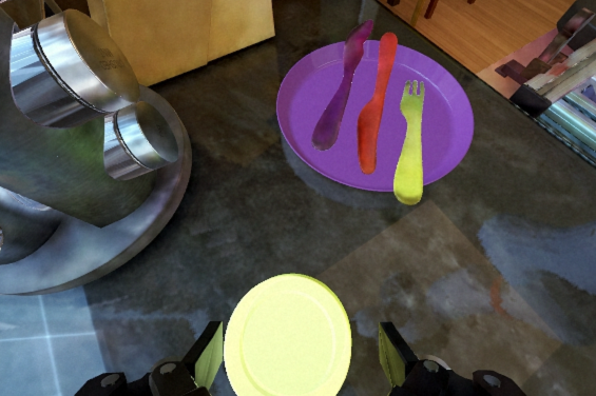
Q1. find the forward offset of the lime green utensil at pixel <411, 111> from the fingertips along the approach axis
Say it as you would aloud.
A1. one hundred four millimetres

Q2. Looking at the image, does the lime green utensil at pixel <411, 111> sit to the right of the end effector? Return a boolean.
A2. true

Q3. Ignoring left-right and up-down, how far ahead of the fingers along the gripper's axis is the purple utensil at pixel <327, 125>? Say it as you would aloud.
A3. one hundred millimetres

Q4. Robot, how far up or down in your own frame do you need to shift to line up with the lime green utensil at pixel <411, 111>? Say it as you would aloud.
A4. up by one hundred fifty-seven millimetres

